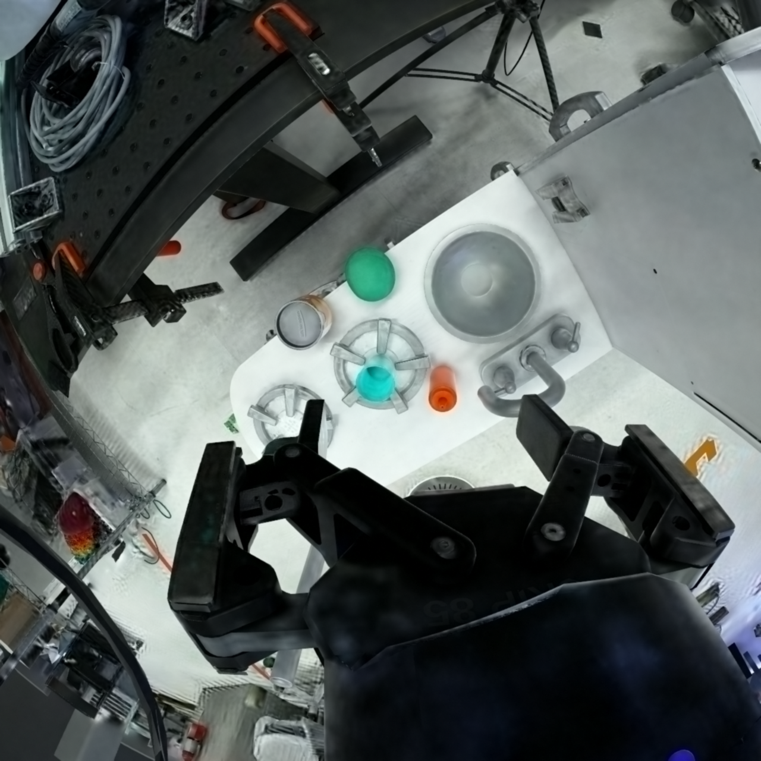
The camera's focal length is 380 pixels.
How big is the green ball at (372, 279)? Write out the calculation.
Real span: about 7.1 cm
Edge pixels: (357, 249), (382, 299)
Span in the image = sqrt((382 - 357)^2 + (299 - 249)^2) = 56 px
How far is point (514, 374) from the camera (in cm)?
51.2
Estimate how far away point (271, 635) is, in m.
0.064
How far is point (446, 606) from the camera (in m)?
0.064
